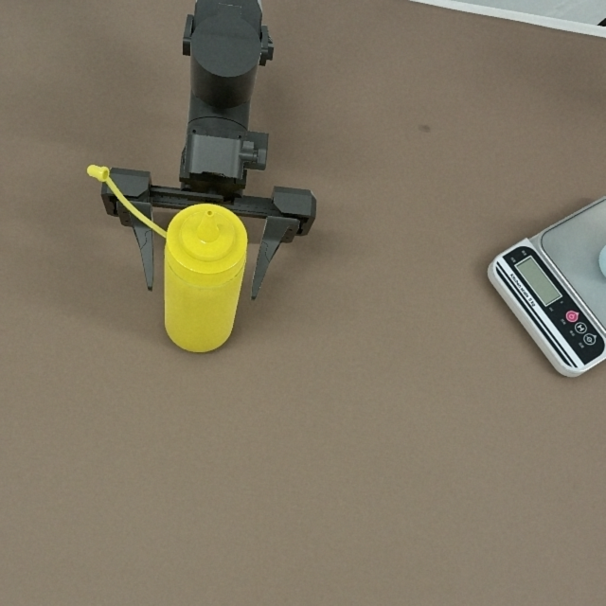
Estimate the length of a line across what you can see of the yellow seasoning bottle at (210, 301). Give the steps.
True size ≈ 6.2 cm
Opposite edges: (164, 295), (236, 305)
Size in pixels = √((236 - 164)² + (305 - 295)²) = 73 px
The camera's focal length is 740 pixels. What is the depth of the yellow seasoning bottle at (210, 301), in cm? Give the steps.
Distance from the camera = focal length × true size / size in pixels = 740 × 6.2 / 73 = 62.8 cm
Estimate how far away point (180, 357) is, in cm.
70.7
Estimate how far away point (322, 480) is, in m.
0.678
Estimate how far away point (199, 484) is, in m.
0.658
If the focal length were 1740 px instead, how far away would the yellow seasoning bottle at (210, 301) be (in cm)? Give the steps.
Distance from the camera = focal length × true size / size in pixels = 1740 × 6.2 / 73 = 147.8 cm
